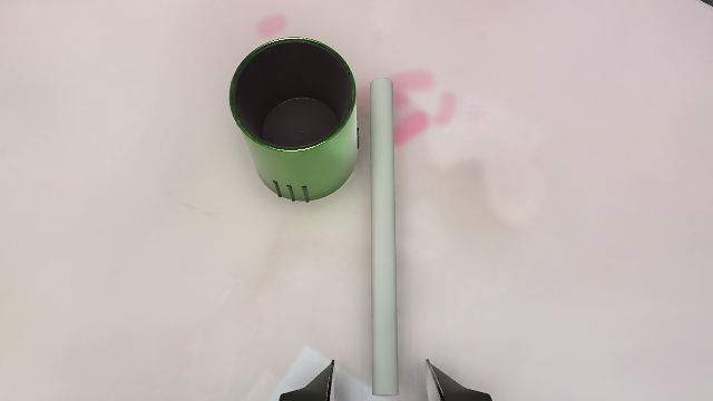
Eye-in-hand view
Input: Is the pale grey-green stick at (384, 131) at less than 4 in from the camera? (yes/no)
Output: no
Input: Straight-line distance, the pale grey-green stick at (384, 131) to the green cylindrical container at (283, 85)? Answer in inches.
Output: 1.5
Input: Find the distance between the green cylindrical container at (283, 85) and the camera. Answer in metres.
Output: 0.216
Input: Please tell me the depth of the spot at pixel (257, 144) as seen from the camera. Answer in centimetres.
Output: 18.9
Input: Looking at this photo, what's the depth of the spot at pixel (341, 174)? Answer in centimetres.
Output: 22.1
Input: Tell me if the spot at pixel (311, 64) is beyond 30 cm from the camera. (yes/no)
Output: no
